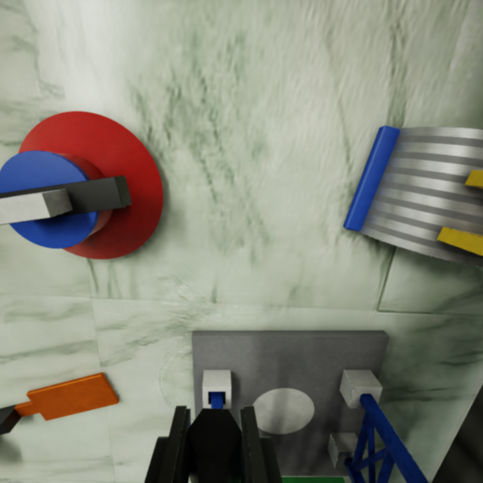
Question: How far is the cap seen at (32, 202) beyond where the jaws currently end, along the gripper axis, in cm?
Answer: I'd say 1.8 cm.

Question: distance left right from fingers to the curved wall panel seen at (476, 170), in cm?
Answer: 17.1 cm to the right to line up with the curved wall panel seen at (476, 170).

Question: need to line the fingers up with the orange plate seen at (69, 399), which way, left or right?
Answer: The answer is left.

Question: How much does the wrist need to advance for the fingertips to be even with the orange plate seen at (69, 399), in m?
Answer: 0.160 m or so.

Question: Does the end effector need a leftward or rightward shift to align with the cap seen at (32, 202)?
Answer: From what I can see, left.

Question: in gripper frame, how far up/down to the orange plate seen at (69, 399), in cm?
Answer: The TCP, moving up or down in the gripper frame to center on the orange plate seen at (69, 399), needs to go 10.2 cm down.

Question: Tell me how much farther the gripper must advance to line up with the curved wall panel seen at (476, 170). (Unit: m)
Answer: Looks like 0.044 m.

